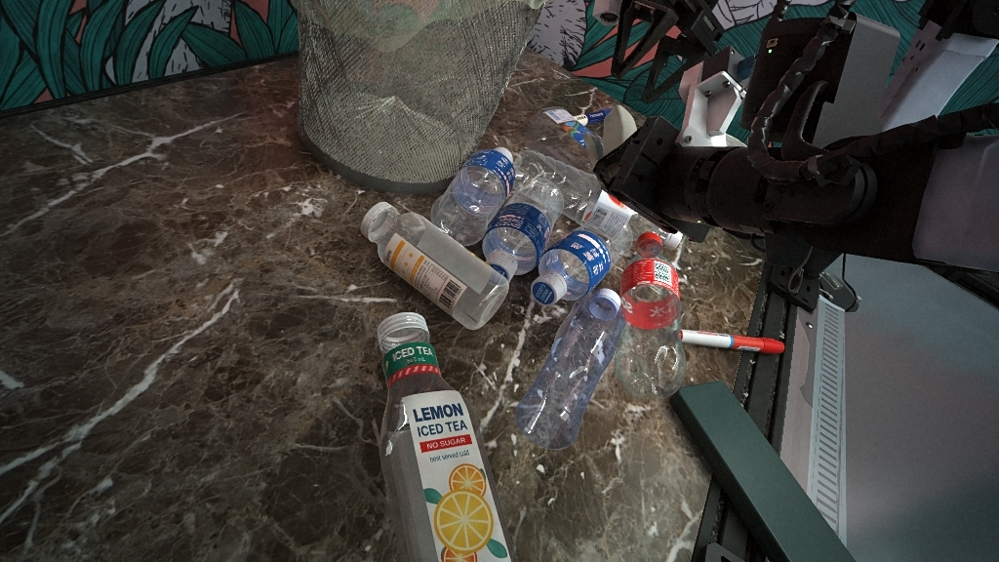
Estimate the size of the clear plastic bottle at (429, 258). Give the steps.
True size: about 14.4 cm
Endpoints: (375, 217), (496, 310)
Apparent size = sqrt((496 - 375)^2 + (310 - 217)^2) = 153 px
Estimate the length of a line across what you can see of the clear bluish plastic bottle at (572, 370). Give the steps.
True size: about 4.8 cm
Endpoints: (546, 359), (598, 382)
Apparent size = sqrt((598 - 546)^2 + (382 - 359)^2) = 57 px
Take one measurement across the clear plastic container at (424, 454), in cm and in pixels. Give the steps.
True size: about 7.1 cm
Endpoints: (382, 466), (481, 438)
Apparent size = sqrt((481 - 382)^2 + (466 - 438)^2) = 103 px
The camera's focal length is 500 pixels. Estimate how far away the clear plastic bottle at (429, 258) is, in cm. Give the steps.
Depth = focal length * true size / apparent size = 500 * 14.4 / 153 = 47.1 cm
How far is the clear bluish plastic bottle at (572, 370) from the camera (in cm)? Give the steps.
Depth = focal length * true size / apparent size = 500 * 4.8 / 57 = 42.1 cm
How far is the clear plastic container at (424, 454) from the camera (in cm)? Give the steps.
Depth = focal length * true size / apparent size = 500 * 7.1 / 103 = 34.5 cm
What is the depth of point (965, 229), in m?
0.203
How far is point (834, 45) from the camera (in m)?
0.275
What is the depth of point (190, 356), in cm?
36.7
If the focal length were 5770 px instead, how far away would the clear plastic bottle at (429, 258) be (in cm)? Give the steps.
Depth = focal length * true size / apparent size = 5770 * 14.4 / 153 = 543.1 cm
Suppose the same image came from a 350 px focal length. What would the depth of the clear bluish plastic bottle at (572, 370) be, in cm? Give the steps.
Depth = focal length * true size / apparent size = 350 * 4.8 / 57 = 29.5 cm
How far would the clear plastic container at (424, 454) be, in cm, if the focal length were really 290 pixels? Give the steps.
Depth = focal length * true size / apparent size = 290 * 7.1 / 103 = 20.0 cm
